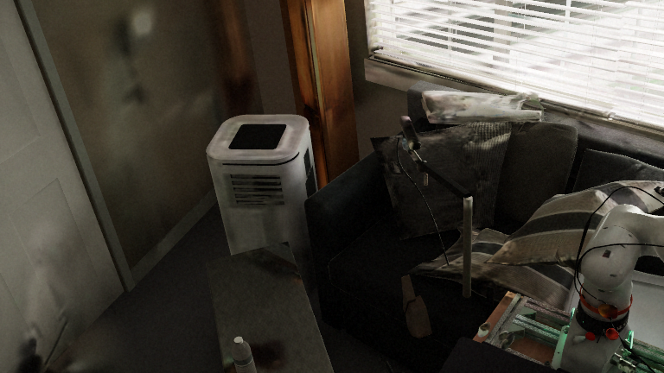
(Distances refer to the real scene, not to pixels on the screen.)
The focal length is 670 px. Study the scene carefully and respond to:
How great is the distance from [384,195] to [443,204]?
318mm

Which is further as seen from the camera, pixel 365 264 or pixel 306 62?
pixel 306 62

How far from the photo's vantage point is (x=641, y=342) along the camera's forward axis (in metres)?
1.747

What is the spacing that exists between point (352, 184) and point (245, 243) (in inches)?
24.74

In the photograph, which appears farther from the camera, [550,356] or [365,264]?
[365,264]

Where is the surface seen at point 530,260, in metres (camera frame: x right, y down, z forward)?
(0.615, 0.229, 2.069)

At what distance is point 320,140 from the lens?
325.6cm

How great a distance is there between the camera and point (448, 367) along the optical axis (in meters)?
1.564

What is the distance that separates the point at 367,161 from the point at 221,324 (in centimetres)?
88.8

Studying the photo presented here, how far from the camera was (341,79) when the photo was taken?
10.742 feet

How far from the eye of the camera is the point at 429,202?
2.608 metres

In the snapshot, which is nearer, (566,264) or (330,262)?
(566,264)

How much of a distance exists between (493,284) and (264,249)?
39.72 inches

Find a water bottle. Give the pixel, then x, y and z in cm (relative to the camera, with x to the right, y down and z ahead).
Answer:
[245,357], at (-28.2, 55.4, 216.8)

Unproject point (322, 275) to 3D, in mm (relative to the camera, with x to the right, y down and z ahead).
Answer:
(-41, 369, 2778)

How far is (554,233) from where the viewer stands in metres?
2.027

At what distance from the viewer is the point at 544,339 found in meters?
1.822

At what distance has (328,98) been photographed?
318.0 centimetres
